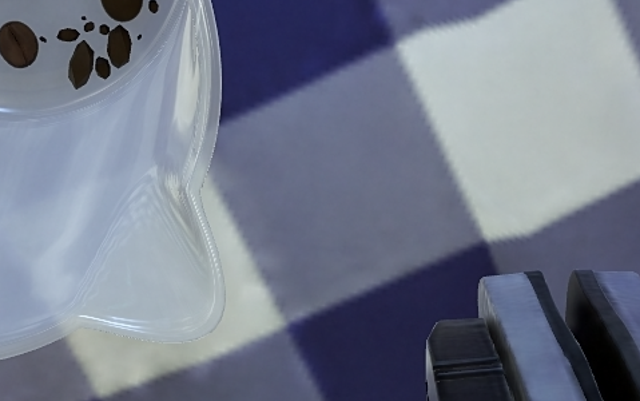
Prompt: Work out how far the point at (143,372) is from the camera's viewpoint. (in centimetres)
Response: About 30.0 cm from the camera.

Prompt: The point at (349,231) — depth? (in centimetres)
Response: Roughly 29.0 cm from the viewpoint.

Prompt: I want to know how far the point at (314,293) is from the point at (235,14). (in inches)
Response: Close to 2.3 in.

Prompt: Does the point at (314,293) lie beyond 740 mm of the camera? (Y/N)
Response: N

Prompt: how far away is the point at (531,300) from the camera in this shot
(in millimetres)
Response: It's roughly 156 mm from the lens.

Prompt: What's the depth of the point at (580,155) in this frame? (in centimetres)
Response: 28.5 cm.

